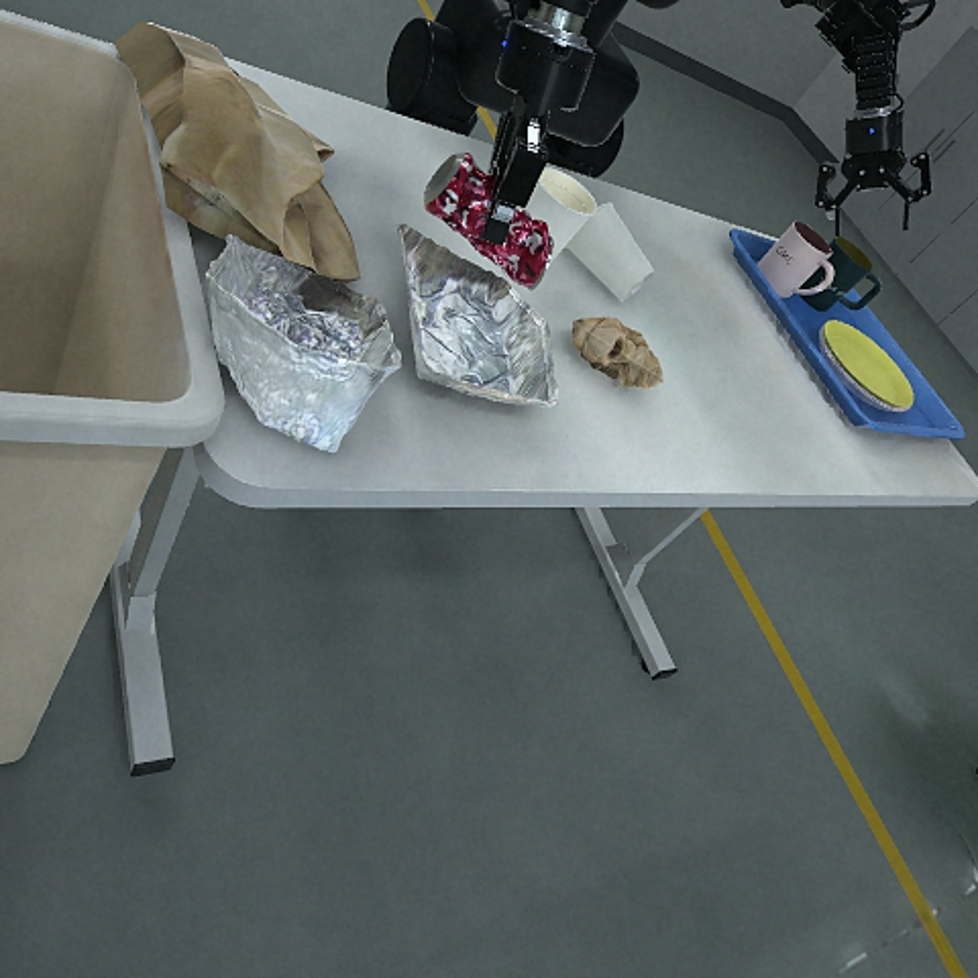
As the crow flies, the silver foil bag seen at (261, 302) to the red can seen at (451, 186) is 190 mm.
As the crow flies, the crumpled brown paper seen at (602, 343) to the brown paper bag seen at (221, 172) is 397 mm.
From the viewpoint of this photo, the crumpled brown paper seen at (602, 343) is 839 mm away.
